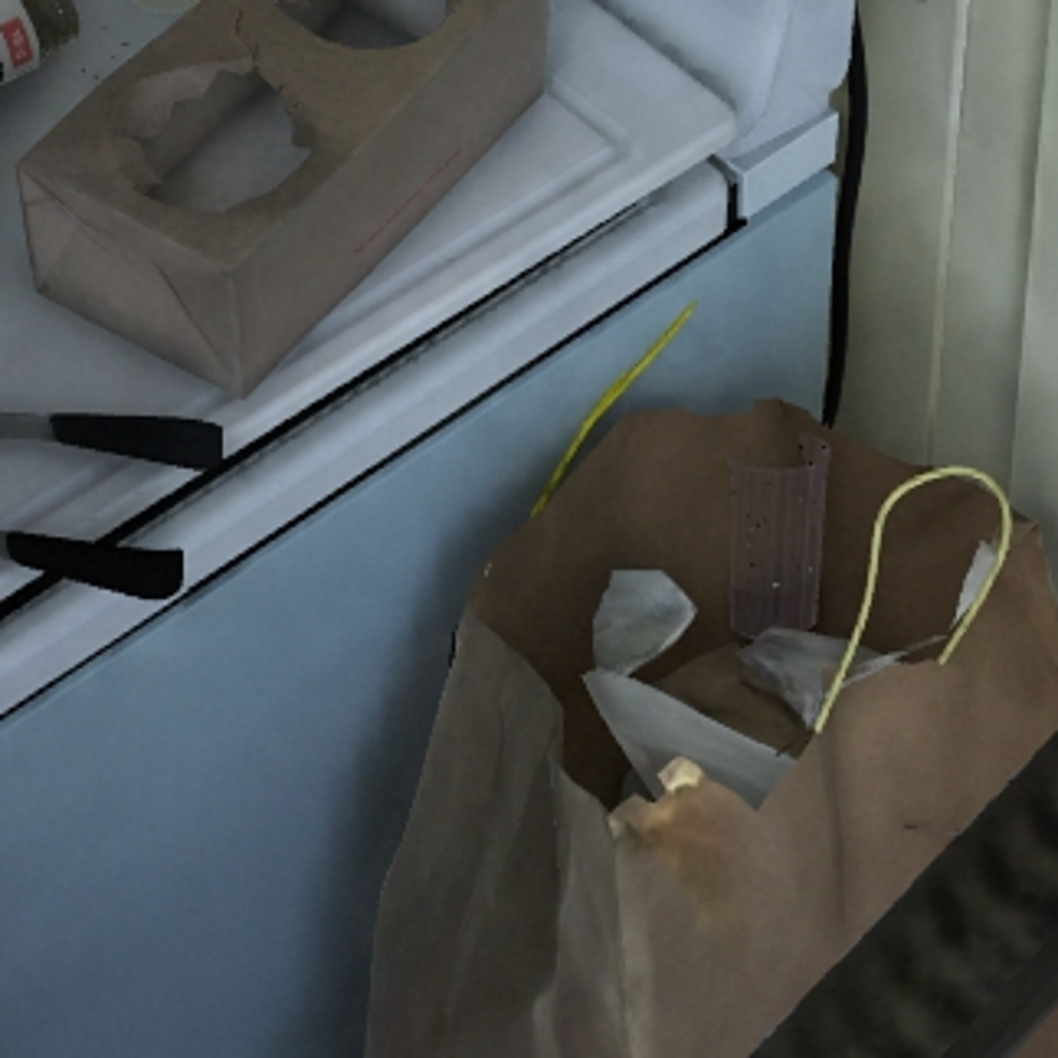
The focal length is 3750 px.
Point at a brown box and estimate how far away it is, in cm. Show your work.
Location: (181, 224)
Edge pixels: (180, 16), (402, 238)
Apparent size = √((402 - 180)² + (238 - 16)²) = 314 px
Physical size ≈ 12.7 cm
Distance from the camera = focal length × physical size / apparent size = 3750 × 12.7 / 314 = 151.7 cm
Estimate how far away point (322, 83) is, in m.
1.51
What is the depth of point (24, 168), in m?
1.48
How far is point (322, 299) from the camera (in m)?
1.52
